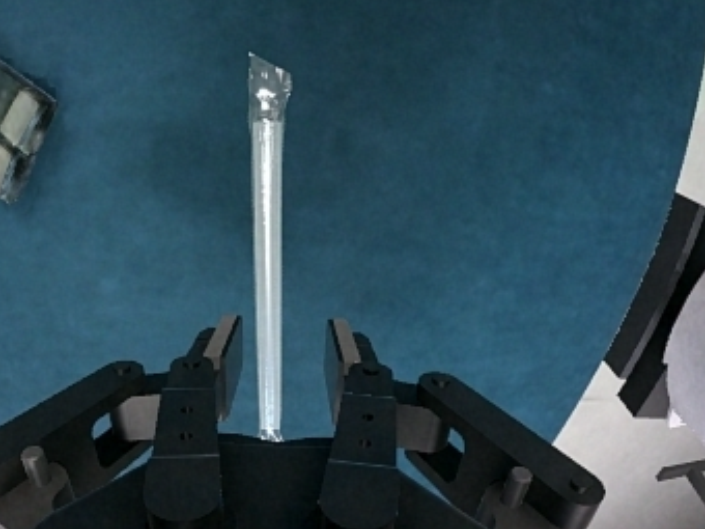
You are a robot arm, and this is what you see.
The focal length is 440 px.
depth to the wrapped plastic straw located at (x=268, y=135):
177 mm.
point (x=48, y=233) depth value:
191 mm.
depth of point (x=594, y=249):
236 mm.
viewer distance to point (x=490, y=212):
219 mm.
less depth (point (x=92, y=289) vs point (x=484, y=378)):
Point (x=92, y=289).
